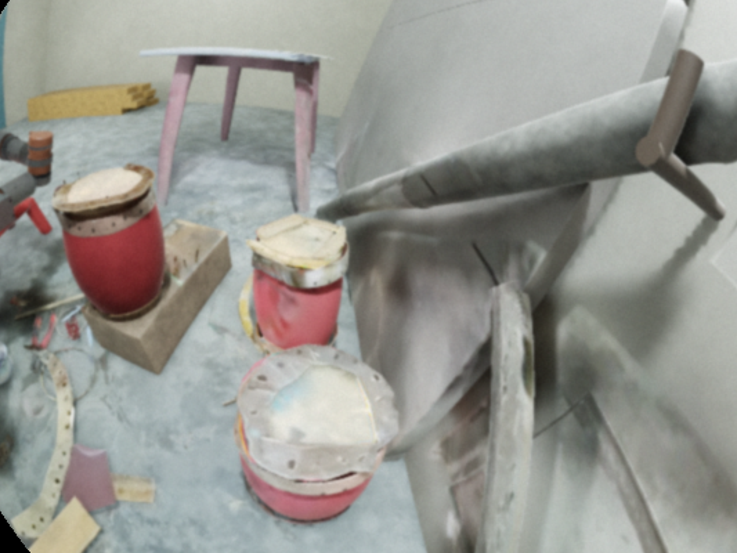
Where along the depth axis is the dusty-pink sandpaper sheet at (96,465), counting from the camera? Approx. 12.2 inches.
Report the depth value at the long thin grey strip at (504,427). Approx. 9.6 inches.
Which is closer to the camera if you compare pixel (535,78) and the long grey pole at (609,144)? The long grey pole at (609,144).
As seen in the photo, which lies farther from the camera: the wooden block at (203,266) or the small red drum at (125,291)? The wooden block.
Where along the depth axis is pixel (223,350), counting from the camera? Approx. 22.6 inches.
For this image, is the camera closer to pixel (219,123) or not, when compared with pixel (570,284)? Nope.
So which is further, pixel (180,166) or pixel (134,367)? Pixel (180,166).
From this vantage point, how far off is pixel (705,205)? Approx. 4.7 inches.
